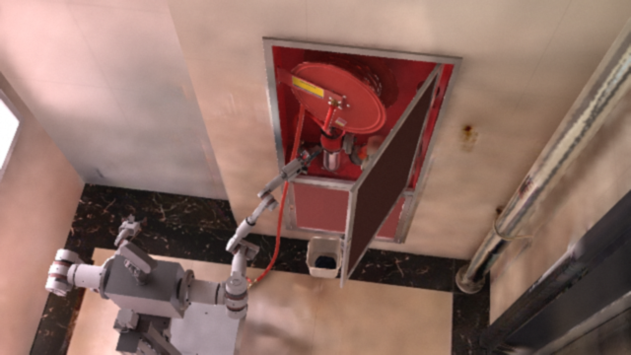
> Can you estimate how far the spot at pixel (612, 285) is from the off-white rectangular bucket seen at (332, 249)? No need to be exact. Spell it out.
one hundred eighty-four centimetres
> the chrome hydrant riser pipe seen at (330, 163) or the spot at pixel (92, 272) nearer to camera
the spot at pixel (92, 272)
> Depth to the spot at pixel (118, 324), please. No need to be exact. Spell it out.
two hundred forty-eight centimetres
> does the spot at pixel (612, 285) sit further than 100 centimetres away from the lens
yes
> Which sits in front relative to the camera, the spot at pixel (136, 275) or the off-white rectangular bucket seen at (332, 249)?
the spot at pixel (136, 275)
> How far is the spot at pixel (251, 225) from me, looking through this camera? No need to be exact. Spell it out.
two hundred eighty-three centimetres
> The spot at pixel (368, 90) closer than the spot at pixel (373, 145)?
yes
